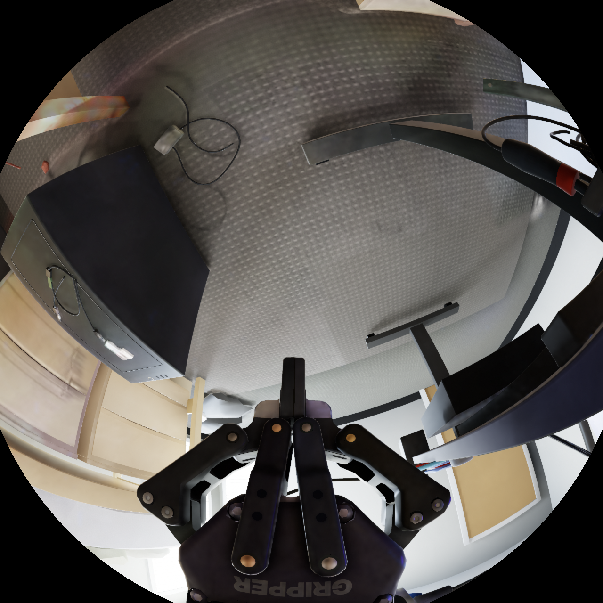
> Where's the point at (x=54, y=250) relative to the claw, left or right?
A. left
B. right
A
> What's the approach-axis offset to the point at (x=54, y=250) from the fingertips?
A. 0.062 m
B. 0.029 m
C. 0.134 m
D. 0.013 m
C
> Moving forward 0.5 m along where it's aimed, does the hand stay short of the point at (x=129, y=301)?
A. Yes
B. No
B
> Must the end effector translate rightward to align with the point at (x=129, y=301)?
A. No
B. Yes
A
